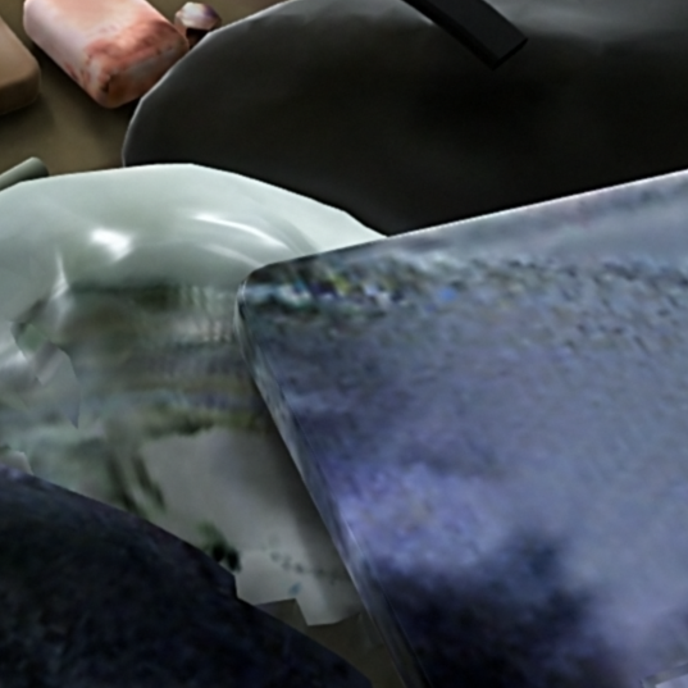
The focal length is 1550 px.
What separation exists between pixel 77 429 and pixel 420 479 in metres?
0.077

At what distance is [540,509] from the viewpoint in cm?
28.0

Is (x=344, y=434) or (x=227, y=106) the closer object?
(x=344, y=434)

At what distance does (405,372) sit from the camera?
0.974 feet

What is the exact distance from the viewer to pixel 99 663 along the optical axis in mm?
233

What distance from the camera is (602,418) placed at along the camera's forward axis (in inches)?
11.64

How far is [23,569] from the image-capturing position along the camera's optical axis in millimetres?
242

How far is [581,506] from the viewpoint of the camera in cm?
28.1

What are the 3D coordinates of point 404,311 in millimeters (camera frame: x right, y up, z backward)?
(12, 6, -307)

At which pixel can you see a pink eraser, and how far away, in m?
(126, 49), 0.488 m

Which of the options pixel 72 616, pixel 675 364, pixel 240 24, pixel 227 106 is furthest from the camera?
pixel 240 24

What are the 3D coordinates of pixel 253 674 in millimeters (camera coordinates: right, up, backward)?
(-14, -52, -241)

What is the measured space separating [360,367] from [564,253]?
56mm

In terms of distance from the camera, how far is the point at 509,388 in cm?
29.8

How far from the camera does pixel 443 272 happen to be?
316 millimetres

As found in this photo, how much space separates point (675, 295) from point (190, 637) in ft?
0.436

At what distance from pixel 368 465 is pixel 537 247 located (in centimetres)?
7.0

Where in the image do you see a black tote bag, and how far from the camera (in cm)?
[655,12], 44.6 cm

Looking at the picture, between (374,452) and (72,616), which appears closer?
(72,616)
